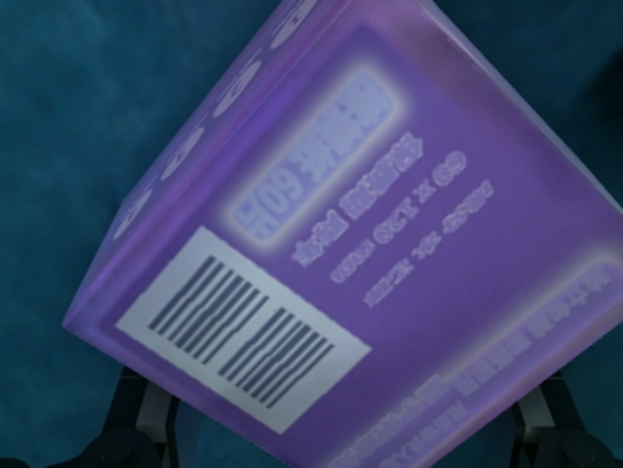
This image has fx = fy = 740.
[request] Find the depth of the spot at pixel 280,326. Report lengths in cm. Round it.
[reply] I'd estimate 11 centimetres.
[request] Tell me if the purple box located at 282,237 is nearer to the camera than 20 centimetres. Reply YES or NO.
[reply] YES
[request] Under 7 centimetres from the camera, the spot at pixel 68,369? Reply YES or NO.
[reply] NO
[request] The spot at pixel 68,369 is how far from the purple box located at 282,237 in cm? Round it.
[reply] Around 9 centimetres.
